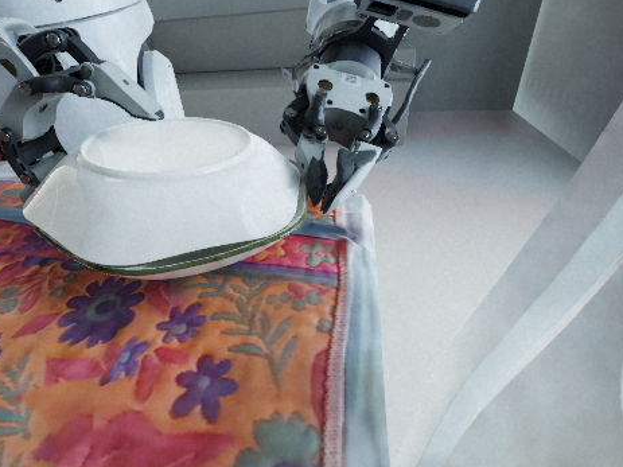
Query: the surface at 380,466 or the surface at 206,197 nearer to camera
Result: surface at 380,466
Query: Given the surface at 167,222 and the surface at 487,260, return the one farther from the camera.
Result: surface at 487,260
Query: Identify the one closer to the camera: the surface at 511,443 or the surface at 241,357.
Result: surface at 241,357
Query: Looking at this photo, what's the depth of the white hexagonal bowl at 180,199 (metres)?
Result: 0.191
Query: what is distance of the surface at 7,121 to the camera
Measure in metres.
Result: 0.214
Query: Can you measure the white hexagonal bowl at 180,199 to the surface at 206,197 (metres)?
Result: 0.014
